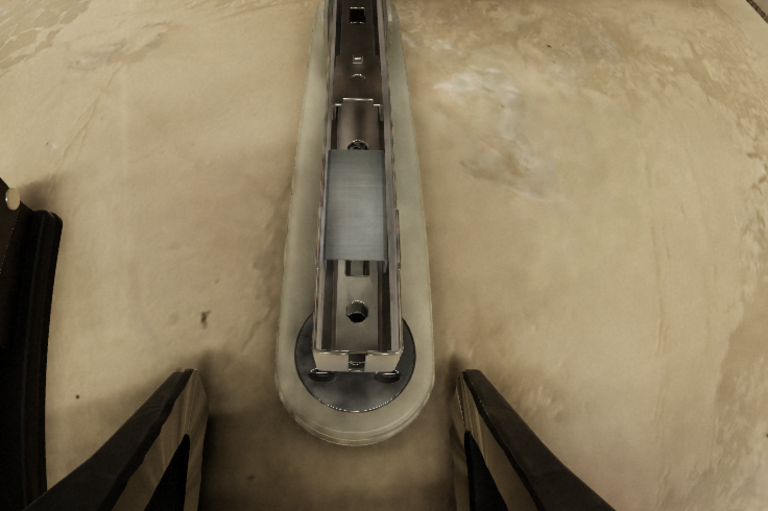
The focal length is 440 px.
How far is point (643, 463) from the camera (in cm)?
9.5
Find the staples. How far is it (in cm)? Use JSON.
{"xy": [346, 220], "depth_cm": 9.0}
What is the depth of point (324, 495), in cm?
9.7
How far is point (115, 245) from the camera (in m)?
0.121
